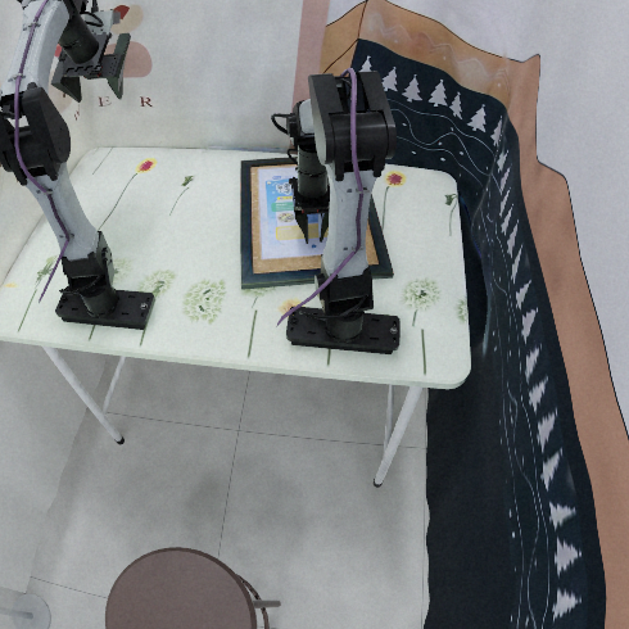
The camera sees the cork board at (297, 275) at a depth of 0.979 m.
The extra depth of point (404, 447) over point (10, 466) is 0.511 m.
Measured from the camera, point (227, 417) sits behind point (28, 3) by 1.039 m.
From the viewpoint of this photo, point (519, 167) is 0.778 m away.
